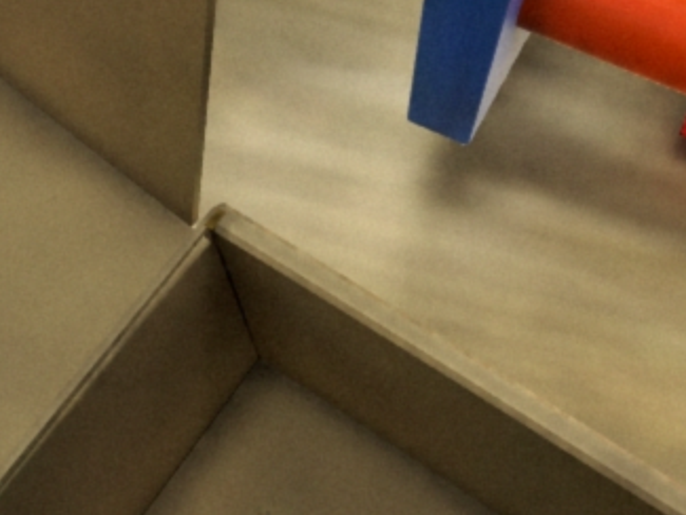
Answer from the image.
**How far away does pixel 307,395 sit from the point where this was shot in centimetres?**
~18.3 centimetres

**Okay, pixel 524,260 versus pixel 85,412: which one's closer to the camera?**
pixel 85,412

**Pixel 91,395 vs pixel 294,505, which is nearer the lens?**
pixel 91,395

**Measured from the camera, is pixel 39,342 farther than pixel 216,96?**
no

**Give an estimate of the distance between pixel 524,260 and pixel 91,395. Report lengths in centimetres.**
~11.5 centimetres

